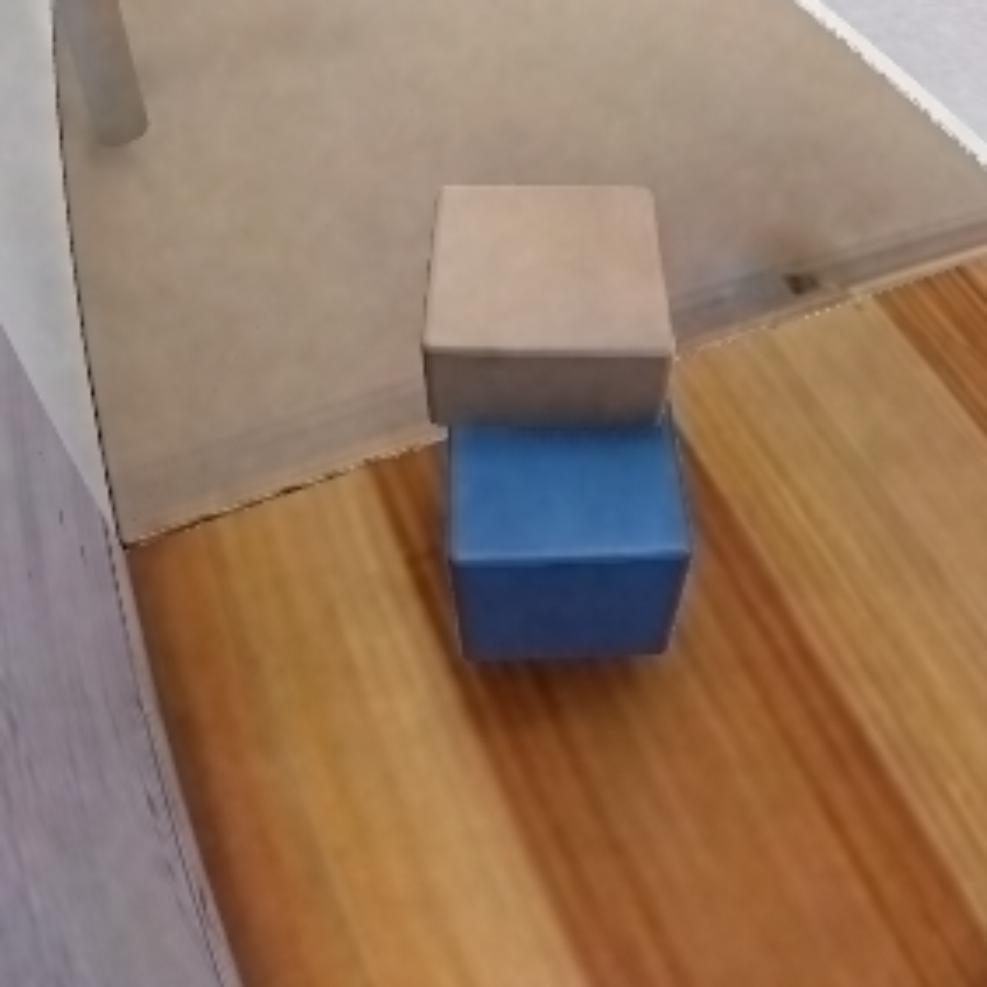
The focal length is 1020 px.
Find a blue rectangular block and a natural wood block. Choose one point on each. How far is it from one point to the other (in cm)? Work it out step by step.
Blue rectangular block: at (610, 572), depth ≈ 11.6 cm
Natural wood block: at (565, 302), depth ≈ 11.7 cm
Gap in the image plane ≈ 3.1 cm
Depth gap = 11.7 − 11.6 = 0.1 cm
Distance = √(gap in the image plane² + depth gap²) = √(3.1² + 0.1²) = 3.1 cm
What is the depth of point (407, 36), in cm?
28.3
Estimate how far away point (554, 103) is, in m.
0.26
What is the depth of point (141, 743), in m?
0.13
